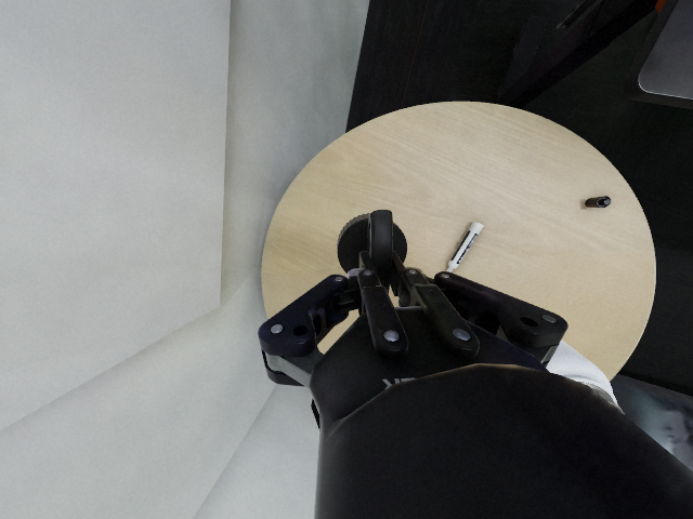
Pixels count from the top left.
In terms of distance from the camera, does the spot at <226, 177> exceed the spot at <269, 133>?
nope
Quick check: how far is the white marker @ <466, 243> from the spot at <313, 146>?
about 57.9 cm
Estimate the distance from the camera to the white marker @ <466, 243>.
about 37.8 cm
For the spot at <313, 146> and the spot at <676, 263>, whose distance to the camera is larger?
the spot at <676, 263>
